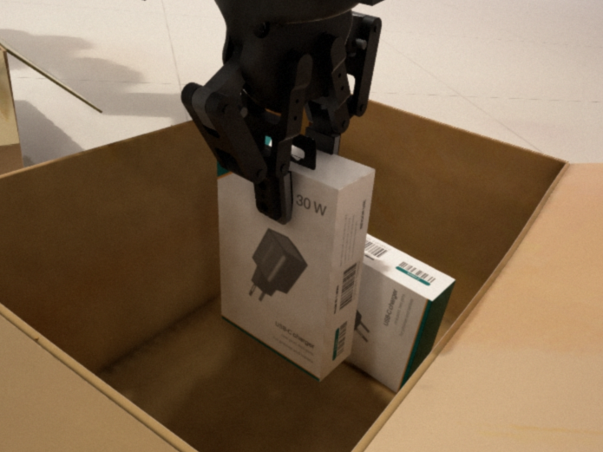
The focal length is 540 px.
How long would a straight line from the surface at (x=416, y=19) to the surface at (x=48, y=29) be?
It comes to 1.231 m.
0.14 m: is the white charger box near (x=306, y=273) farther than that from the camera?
yes
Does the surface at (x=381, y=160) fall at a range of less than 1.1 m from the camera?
yes
